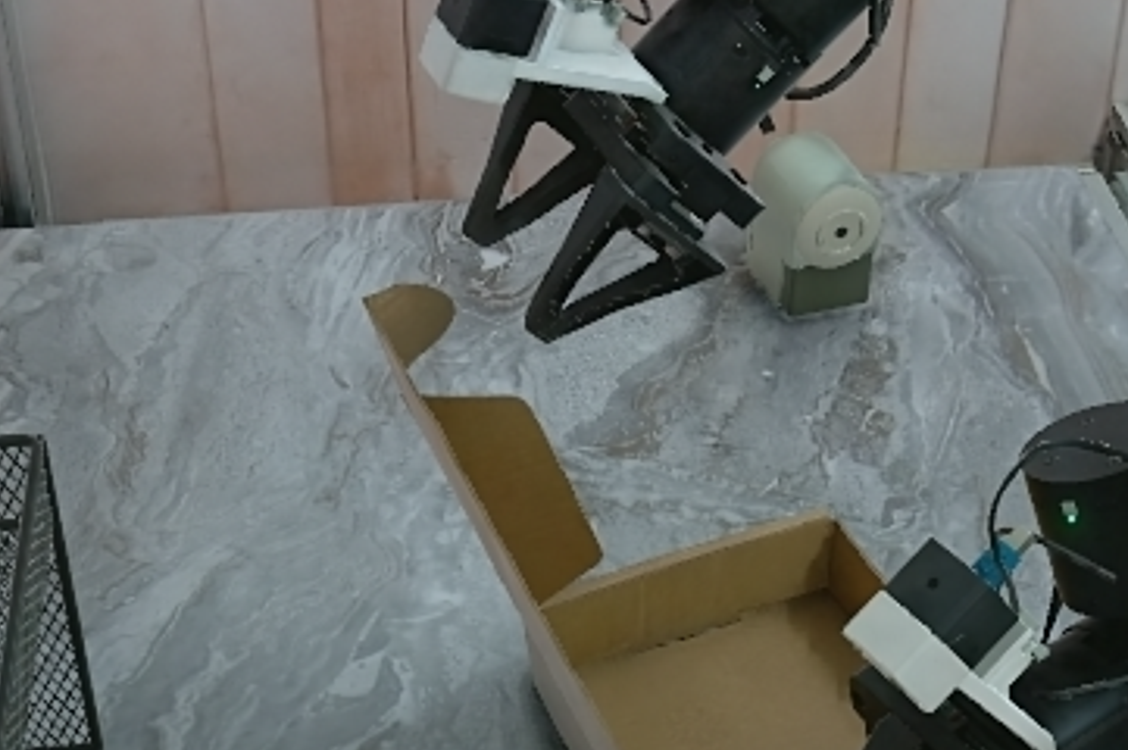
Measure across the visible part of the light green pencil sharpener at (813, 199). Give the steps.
Physical size ≈ 10.4 cm
Endpoints: (813, 131), (813, 311)
Size in the image = 311 - 131 = 180 px
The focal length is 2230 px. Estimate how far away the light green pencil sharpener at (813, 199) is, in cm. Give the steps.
Depth = focal length · physical size / size in the image = 2230 · 10.4 / 180 = 128.8 cm
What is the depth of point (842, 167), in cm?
126.5
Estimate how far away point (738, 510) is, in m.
1.166
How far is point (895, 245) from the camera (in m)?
1.358
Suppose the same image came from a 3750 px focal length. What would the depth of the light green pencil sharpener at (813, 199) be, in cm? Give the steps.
Depth = focal length · physical size / size in the image = 3750 · 10.4 / 180 = 216.7 cm
